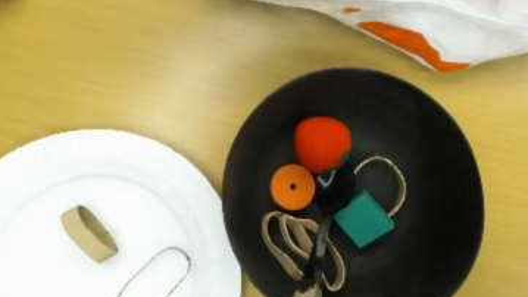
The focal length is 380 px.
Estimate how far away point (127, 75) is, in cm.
32.8
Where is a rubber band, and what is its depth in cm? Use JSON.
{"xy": [294, 271], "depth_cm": 26.5}
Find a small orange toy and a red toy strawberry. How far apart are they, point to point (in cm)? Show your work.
Small orange toy: at (306, 185), depth ≈ 29.6 cm
Red toy strawberry: at (311, 140), depth ≈ 27.0 cm
Offset in the image plane ≈ 3.7 cm
Depth offset = 29.6 − 27.0 = 2.6 cm
Total distance = √(offset in the image plane² + depth offset²) = √(3.7² + 2.6²) = 4.5 cm
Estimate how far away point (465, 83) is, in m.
0.338
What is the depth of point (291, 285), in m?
0.262
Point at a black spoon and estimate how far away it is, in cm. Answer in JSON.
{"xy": [334, 196], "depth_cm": 29.7}
